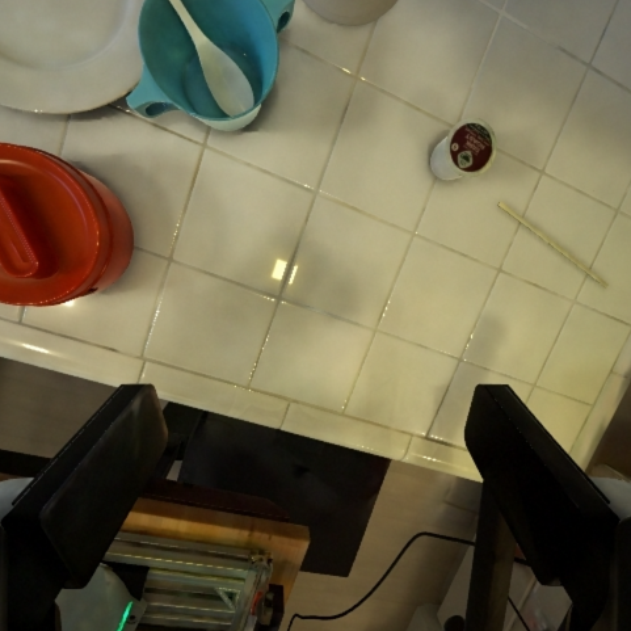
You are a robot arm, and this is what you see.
Next: the coffee pod located at (x=455, y=151) or the spot at pixel (x=183, y=629), which is closer to the camera? Answer: coffee pod located at (x=455, y=151)
How far back from the lens is the spoon located at (x=238, y=101)? Measure in inches. Just the number. Answer: 11.5
which is deeper the spot at pixel (x=466, y=413) or the spot at pixel (x=138, y=522) Answer: spot at pixel (x=138, y=522)
How far into the scene is the spot at pixel (x=315, y=260), counting from the camera? Measure in inches. Just the number. Answer: 13.2
